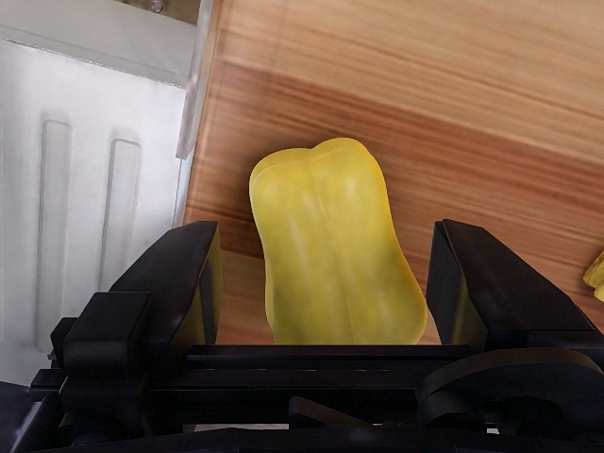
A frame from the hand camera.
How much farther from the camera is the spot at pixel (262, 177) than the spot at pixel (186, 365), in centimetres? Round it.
4
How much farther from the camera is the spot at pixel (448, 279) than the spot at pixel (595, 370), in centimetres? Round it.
4
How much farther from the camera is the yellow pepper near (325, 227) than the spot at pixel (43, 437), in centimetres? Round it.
5
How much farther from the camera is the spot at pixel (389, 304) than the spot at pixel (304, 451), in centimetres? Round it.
7
